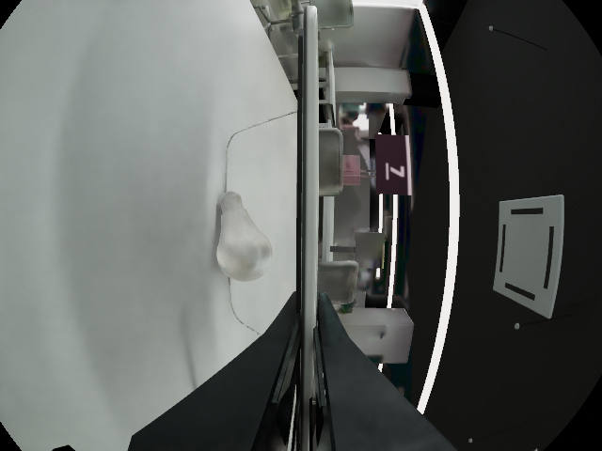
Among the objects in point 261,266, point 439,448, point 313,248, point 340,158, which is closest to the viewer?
point 439,448

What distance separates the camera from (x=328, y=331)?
66 millimetres

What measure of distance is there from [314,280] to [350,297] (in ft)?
5.457

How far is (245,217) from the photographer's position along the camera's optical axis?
10.76 inches

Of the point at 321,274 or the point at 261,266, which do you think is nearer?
the point at 261,266

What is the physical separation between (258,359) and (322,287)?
1588mm

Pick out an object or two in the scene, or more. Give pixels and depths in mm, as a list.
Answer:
- thin rectangular slab (305, 280): 67 mm
- white light bulb (246, 259): 251 mm

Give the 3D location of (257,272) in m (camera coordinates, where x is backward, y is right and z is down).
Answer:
(-0.261, -0.047, 0.050)

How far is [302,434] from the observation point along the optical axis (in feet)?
0.244

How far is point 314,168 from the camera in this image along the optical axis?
0.063 meters

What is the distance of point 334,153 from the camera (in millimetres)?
1488

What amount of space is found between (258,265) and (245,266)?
1.4 cm

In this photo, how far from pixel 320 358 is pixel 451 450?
0.120 feet

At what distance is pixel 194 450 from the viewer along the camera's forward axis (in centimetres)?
2.4

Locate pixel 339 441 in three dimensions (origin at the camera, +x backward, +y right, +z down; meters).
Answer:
(-0.028, 0.006, 0.034)

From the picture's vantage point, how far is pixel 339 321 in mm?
72

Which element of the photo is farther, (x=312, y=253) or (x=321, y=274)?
(x=321, y=274)

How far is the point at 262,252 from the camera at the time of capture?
0.262 metres
